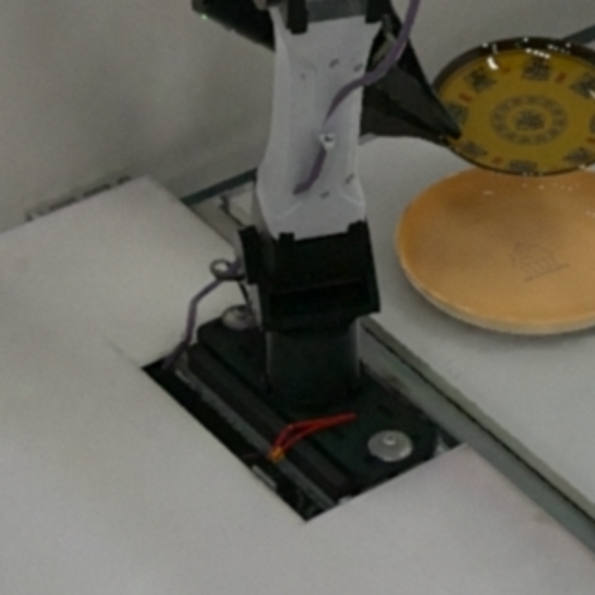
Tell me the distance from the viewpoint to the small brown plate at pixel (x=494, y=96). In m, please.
The small brown plate at pixel (x=494, y=96) sits about 2.02 m away.

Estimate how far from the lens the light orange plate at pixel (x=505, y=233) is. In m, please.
It's 2.07 m away.

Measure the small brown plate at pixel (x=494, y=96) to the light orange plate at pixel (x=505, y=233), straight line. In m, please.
It comes to 0.11 m.

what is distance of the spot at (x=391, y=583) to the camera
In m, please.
Depth: 1.78 m.

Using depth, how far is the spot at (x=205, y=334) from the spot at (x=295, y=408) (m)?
The distance is about 0.11 m.

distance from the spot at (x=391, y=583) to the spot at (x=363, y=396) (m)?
Around 0.17 m.

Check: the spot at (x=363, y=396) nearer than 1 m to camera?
No.

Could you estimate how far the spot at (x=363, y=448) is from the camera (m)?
Estimated at 1.86 m.

